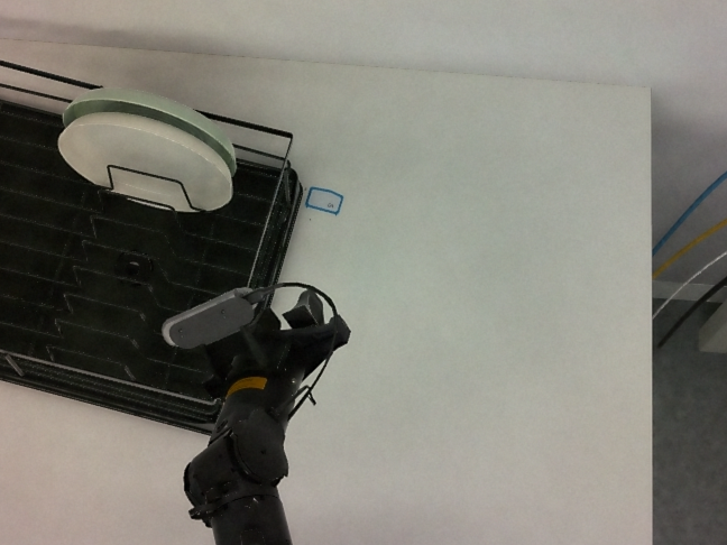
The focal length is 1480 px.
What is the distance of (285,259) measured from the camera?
5.242 feet

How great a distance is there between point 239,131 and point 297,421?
13.15 inches

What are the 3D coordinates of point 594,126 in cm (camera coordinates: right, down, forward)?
(25.9, -16.4, 166.1)

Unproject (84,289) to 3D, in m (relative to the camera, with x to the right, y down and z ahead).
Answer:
(-0.294, 0.018, 1.567)

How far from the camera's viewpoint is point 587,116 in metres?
1.664

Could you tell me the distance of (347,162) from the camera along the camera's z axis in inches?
64.43

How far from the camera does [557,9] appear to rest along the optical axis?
152.3cm

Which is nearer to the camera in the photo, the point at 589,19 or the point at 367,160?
the point at 589,19

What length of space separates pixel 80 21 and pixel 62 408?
0.423m

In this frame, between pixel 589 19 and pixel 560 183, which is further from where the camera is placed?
pixel 560 183

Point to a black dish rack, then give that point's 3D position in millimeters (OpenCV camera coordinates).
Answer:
(245, 125), at (-121, -151, 1512)

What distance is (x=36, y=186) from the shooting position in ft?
5.257

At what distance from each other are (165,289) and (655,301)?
3.497ft

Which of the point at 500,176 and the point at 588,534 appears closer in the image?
the point at 588,534

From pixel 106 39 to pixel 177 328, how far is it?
534mm

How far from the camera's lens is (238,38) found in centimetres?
163.2

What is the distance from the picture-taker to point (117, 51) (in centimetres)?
167.0

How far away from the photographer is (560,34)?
1573 mm
